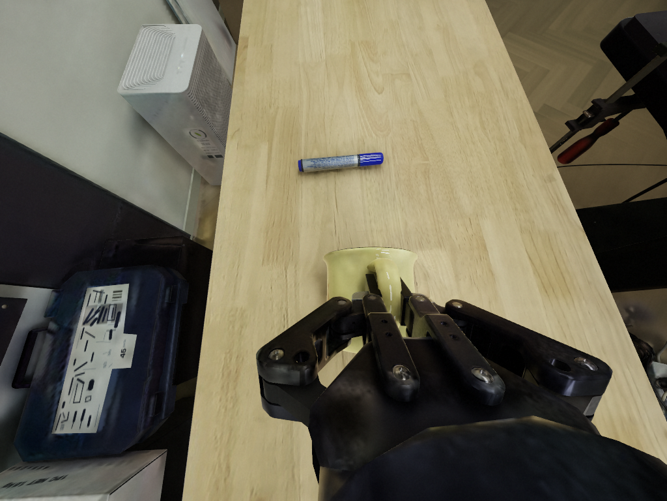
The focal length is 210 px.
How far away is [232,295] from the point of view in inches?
10.78

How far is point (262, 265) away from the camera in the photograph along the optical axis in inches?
11.21

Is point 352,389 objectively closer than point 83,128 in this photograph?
Yes

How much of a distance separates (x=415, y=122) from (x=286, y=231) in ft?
0.916

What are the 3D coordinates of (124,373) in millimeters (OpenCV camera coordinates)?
(-443, 261, 446)

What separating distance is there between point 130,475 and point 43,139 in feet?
2.622

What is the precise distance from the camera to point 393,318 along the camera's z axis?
0.096 metres

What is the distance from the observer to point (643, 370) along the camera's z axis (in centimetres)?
23.7

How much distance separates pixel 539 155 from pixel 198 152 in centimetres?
110.5

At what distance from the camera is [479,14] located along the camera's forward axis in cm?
42.6

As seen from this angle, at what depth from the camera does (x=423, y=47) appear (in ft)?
1.320

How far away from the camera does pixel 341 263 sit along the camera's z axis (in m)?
0.189

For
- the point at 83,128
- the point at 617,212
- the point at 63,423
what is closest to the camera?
the point at 63,423

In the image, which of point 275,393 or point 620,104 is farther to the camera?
point 620,104

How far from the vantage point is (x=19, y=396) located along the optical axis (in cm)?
46.0

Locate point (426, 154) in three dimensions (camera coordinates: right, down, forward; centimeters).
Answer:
(14.7, -15.0, 33.0)

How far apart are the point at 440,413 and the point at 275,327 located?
0.230 m
